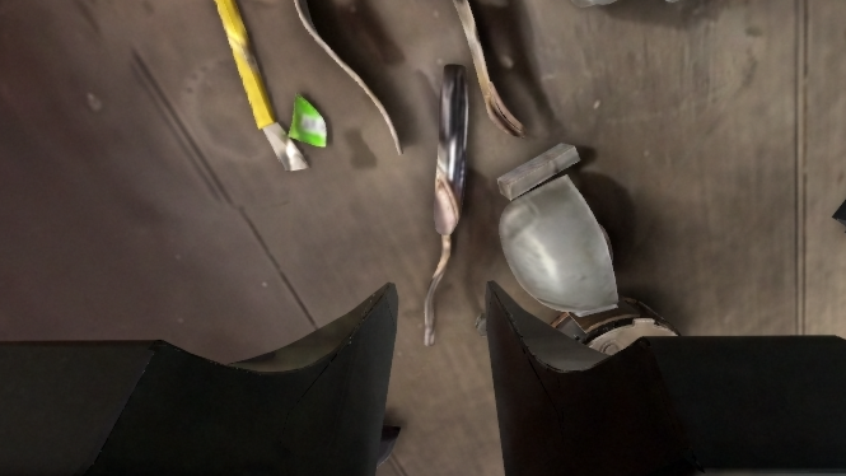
What is the longest dimension of the grey rounded cover? In mm, please. Leave out the unit. Answer: 108
